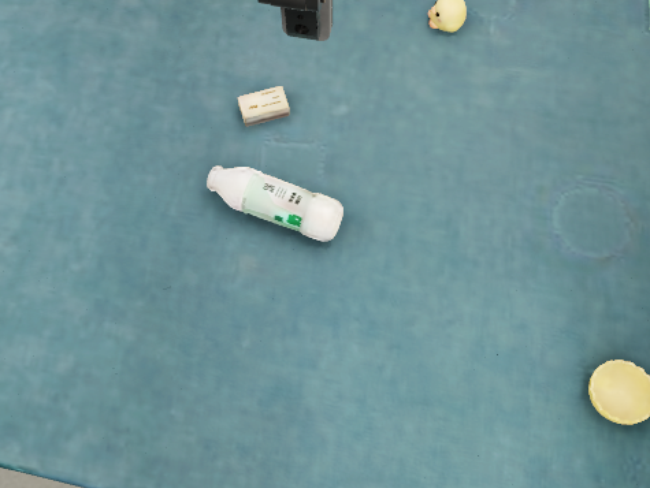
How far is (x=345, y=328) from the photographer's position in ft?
2.004

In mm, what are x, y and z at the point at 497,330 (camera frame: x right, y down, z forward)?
(137, 69, 612)

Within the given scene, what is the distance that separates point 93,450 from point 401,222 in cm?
31.3

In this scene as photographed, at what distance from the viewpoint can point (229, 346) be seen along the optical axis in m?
0.604

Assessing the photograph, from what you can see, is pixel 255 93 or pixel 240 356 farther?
pixel 255 93

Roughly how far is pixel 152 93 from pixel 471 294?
1.153ft

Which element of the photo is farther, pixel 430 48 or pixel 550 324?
pixel 430 48

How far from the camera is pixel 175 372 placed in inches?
23.40

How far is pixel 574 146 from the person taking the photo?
684 mm

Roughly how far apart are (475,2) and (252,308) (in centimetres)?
38.9

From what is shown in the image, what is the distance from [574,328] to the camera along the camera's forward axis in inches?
24.13

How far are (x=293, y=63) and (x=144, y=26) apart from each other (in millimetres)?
161

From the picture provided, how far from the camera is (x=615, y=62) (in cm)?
72.3

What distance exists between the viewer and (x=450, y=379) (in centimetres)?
59.5

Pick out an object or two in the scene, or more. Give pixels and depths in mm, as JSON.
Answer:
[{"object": "yellow round shell", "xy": [631, 386], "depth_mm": 590}, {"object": "cream eraser block", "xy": [264, 110], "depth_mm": 684}, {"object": "white bottle", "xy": [294, 213], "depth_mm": 617}, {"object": "small yellow toy", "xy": [445, 18], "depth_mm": 721}]

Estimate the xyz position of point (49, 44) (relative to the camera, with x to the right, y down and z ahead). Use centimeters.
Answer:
(-27.9, -20.3, 73.2)

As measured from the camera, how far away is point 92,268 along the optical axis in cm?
63.1

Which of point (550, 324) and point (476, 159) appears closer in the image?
point (550, 324)
